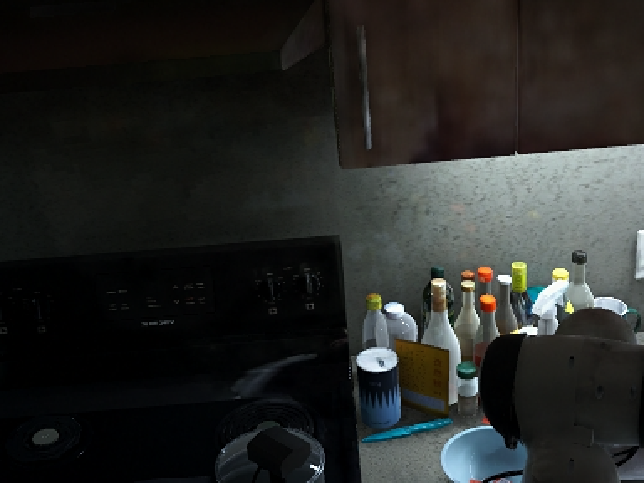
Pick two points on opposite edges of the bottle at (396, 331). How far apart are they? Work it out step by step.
Real size ≈ 8.7 cm
Edge pixels: (374, 334), (417, 330)
Size in pixels = √((417 - 374)² + (334 - 330)²) = 43 px
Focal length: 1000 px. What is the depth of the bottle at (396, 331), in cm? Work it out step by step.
Depth = focal length × real size / size in pixels = 1000 × 8.7 / 43 = 202.3 cm
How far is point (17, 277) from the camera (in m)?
1.99
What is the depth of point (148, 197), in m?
2.04
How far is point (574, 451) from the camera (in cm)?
98.1
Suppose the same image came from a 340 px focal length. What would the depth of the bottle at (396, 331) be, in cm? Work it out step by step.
Depth = focal length × real size / size in pixels = 340 × 8.7 / 43 = 68.8 cm
